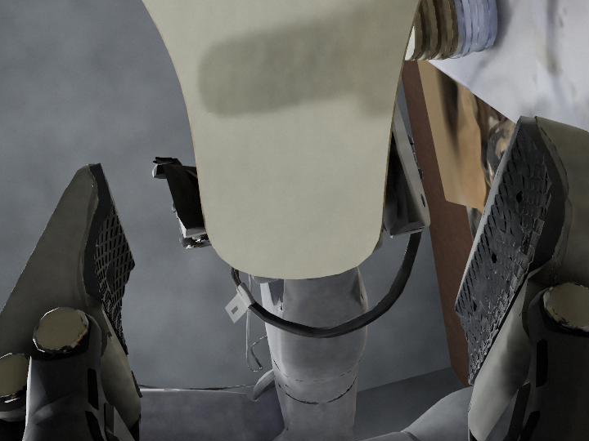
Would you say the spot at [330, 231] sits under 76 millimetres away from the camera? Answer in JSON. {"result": false}
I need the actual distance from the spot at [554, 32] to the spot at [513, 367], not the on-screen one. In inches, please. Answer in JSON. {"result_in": 10.3}
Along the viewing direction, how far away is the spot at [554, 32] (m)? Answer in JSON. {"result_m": 0.300}
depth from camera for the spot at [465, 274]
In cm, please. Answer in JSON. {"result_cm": 13.3}
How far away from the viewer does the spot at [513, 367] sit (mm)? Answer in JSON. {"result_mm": 91}
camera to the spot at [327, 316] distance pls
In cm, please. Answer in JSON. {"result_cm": 42.9}
